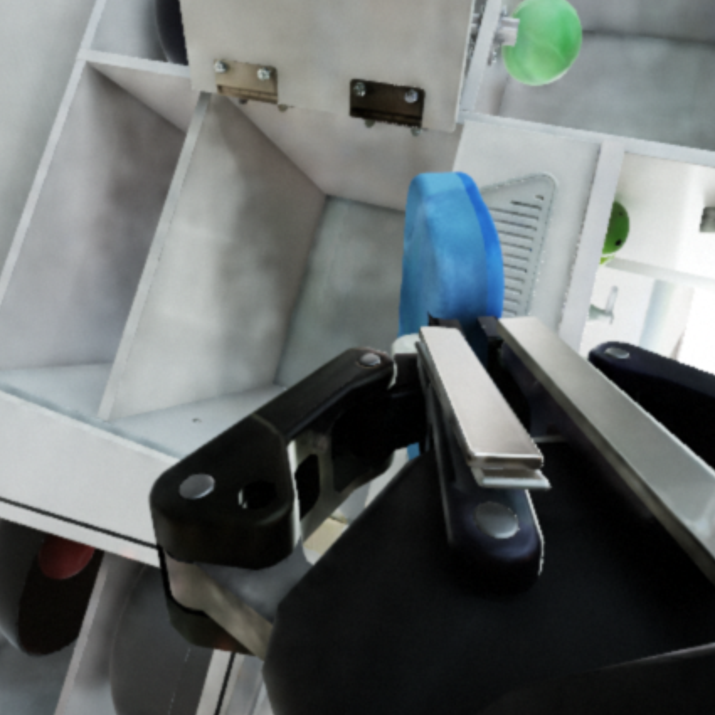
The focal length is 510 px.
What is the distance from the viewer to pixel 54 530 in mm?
342

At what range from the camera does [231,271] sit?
0.43 meters

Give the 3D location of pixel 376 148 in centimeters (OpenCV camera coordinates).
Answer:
(1.5, -16.9, 37.1)

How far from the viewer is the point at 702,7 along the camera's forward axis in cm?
42.9

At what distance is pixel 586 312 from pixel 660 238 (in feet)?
0.71

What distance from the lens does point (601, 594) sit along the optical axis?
71mm

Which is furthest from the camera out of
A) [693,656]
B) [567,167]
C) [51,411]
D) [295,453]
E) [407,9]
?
[51,411]

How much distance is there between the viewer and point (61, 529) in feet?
1.12

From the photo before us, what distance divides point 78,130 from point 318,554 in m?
0.34

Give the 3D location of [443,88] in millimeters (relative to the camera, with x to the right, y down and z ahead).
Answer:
(49, -155, 259)

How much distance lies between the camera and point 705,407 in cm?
10.3

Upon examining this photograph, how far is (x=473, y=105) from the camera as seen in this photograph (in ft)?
0.92

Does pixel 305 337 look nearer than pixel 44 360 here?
No

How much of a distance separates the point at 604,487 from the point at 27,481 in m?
0.36

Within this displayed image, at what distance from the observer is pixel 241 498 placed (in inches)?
3.33

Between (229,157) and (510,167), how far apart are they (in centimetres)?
21.7

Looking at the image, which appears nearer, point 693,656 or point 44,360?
point 693,656
